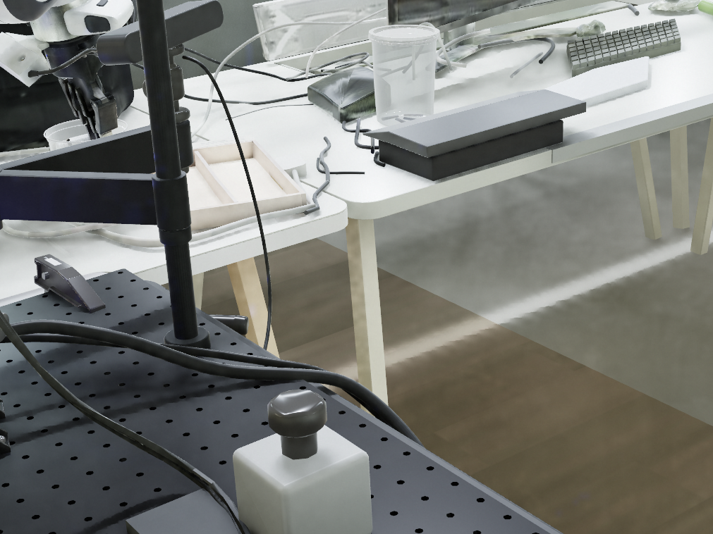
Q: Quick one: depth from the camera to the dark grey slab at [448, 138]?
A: about 5.8 feet
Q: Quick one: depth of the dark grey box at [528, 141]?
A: about 6.1 feet
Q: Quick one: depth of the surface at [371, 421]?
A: about 3.7 feet
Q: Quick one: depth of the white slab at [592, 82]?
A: about 7.0 feet
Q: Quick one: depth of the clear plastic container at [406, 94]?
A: about 6.5 feet
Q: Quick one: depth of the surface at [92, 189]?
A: about 3.9 feet
